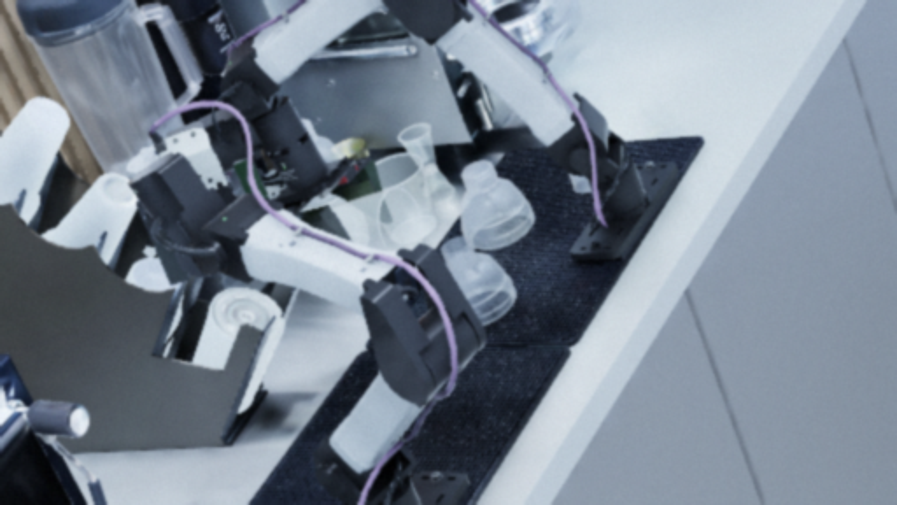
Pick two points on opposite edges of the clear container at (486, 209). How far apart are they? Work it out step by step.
Real size ~ 9.1 cm
Endpoints: (466, 189), (516, 239)
Size in pixels = sqrt((516 - 466)**2 + (239 - 189)**2) = 71 px
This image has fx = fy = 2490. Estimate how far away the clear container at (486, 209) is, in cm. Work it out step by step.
Distance = focal length * real size / size in pixels = 2490 * 9.1 / 71 = 319.1 cm
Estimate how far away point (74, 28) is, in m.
3.103
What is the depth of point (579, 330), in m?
2.930
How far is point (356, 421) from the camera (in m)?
2.540
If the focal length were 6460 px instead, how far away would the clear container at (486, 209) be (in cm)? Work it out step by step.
Distance = focal length * real size / size in pixels = 6460 * 9.1 / 71 = 828.0 cm
